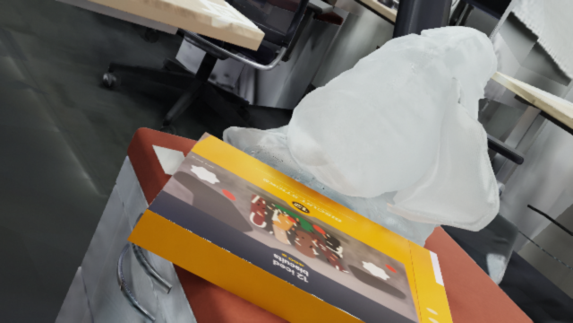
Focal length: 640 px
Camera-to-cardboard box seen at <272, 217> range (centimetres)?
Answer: 72.7
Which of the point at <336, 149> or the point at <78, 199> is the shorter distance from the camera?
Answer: point at <336, 149>
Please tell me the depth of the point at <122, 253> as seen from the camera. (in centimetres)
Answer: 80.0
